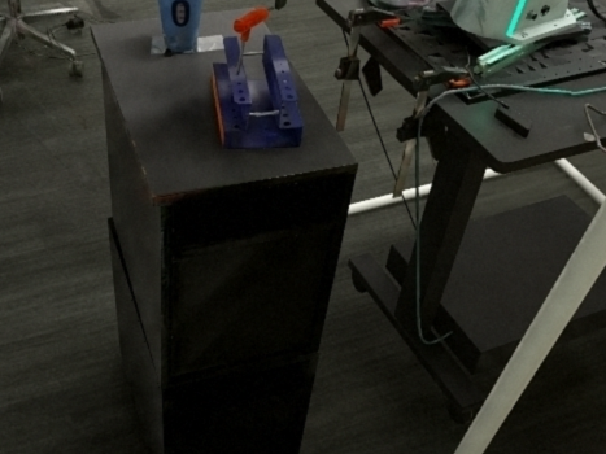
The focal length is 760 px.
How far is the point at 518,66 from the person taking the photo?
138.5 cm

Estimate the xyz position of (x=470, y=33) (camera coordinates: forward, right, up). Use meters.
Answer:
(1.404, 0.289, 0.338)

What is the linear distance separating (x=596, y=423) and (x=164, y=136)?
1.479 meters

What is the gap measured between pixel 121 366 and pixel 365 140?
4.371 ft

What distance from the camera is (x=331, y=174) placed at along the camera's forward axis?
1171 mm

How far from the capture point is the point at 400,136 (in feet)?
4.395

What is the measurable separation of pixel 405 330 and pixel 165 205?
1023mm

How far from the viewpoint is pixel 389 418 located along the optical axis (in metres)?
1.995

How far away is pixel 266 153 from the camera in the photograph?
1.171 meters

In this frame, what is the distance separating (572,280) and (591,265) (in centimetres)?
3.0

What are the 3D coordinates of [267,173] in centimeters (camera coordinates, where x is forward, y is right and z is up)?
(113.7, -5.4, 7.9)

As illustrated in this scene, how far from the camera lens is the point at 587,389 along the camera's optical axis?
84.45 inches

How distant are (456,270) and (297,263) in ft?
2.666

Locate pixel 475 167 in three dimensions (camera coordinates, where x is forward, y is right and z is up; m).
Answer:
(1.605, 0.346, 0.117)

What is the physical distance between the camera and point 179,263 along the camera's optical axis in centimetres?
119.4

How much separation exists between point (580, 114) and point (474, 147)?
0.206 metres

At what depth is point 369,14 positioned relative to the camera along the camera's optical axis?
1.425 m

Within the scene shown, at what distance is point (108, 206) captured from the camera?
2.473 metres
